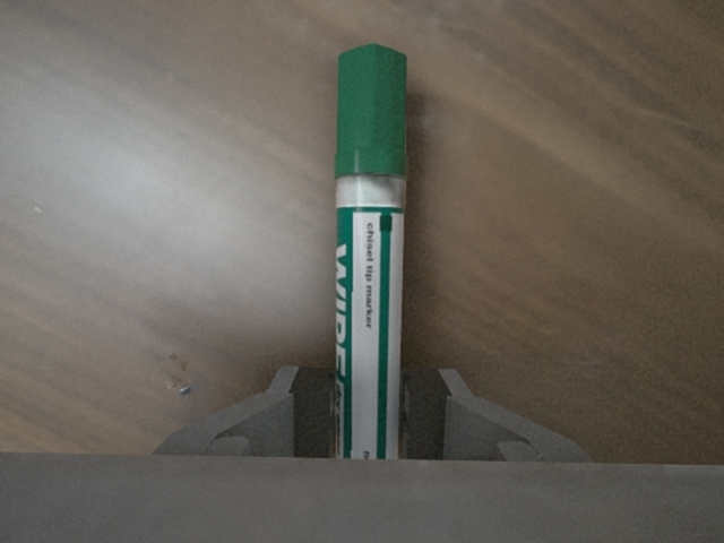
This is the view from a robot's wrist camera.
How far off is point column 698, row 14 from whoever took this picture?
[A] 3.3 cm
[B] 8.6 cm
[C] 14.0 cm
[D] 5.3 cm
B

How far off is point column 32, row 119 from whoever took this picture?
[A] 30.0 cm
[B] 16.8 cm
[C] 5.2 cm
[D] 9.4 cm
D

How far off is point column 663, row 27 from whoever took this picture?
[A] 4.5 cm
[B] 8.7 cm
B

